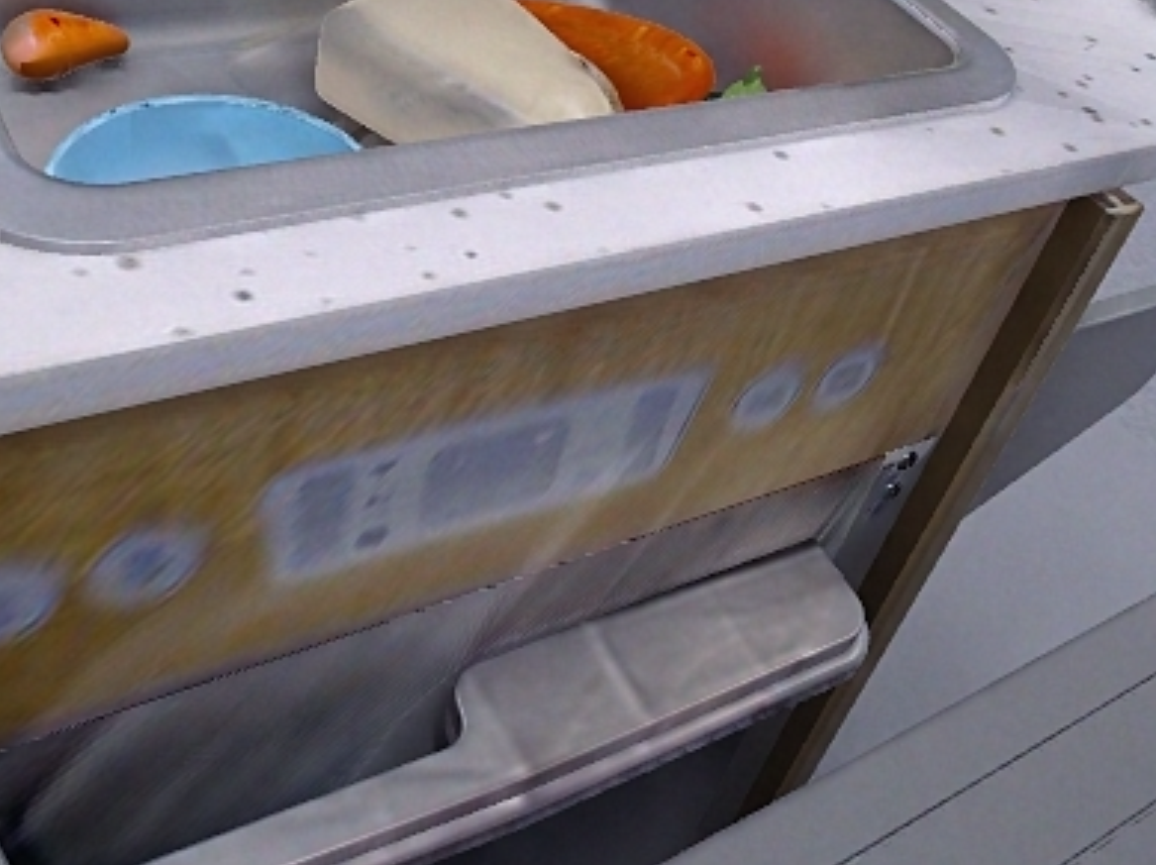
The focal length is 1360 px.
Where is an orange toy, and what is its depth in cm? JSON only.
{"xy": [72, 40], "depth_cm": 36.1}
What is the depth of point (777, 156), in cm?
29.3
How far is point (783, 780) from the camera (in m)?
0.50
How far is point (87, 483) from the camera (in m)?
0.23
